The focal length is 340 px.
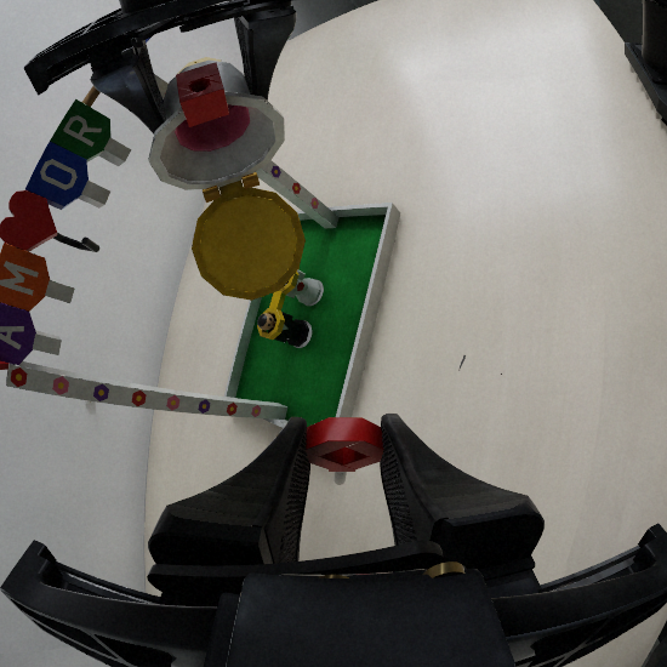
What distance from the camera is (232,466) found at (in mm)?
384

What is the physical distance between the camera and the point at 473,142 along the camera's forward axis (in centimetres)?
29.9

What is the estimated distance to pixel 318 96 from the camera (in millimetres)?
474

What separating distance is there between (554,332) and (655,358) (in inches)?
3.47

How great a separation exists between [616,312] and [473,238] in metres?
0.141

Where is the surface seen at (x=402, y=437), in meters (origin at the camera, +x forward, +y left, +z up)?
(0.098, -0.020, -0.031)

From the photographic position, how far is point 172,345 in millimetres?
523

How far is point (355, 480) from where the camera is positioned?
0.956 ft

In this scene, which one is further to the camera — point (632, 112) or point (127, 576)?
point (127, 576)

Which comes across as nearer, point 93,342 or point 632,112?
point 632,112

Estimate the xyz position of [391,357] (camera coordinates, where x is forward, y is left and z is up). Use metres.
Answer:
(0.301, -0.052, -0.021)

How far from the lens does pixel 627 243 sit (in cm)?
19.8

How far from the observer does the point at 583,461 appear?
190mm

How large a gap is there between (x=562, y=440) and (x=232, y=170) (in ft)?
0.965

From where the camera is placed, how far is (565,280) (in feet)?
0.742

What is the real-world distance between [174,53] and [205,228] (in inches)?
23.45

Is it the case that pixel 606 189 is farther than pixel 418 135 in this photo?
No
